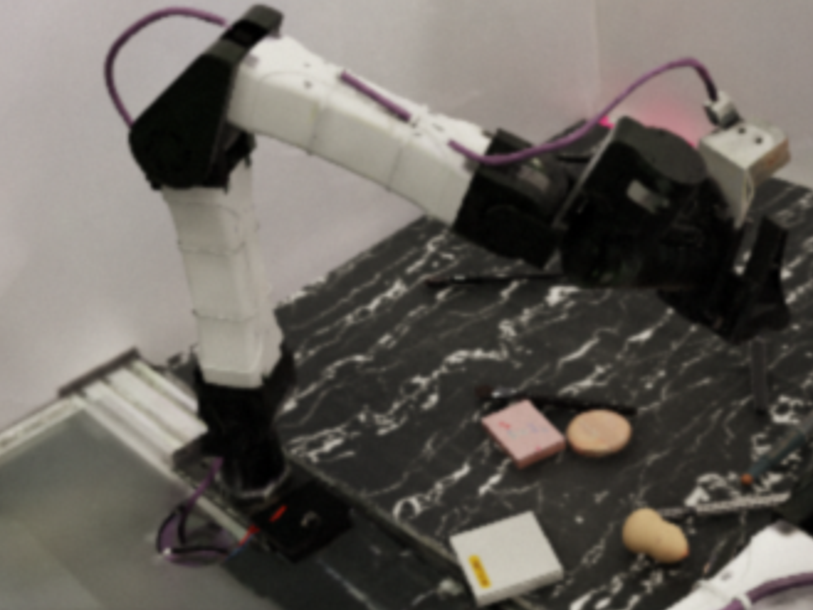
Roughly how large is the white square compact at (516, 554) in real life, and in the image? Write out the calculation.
Physical span ≈ 7.8 cm
Opposite edges: (462, 572), (548, 544)
Span in the image = √((548 - 462)² + (572 - 544)²) = 90 px
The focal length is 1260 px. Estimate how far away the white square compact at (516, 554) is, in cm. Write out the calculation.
Distance = focal length · physical span / span in the image = 1260 · 7.8 / 90 = 109.2 cm
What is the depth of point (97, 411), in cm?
132.2
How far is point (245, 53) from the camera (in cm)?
87.0
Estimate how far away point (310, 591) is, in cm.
107.7
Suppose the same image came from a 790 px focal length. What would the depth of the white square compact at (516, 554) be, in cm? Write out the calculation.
Distance = focal length · physical span / span in the image = 790 · 7.8 / 90 = 68.5 cm
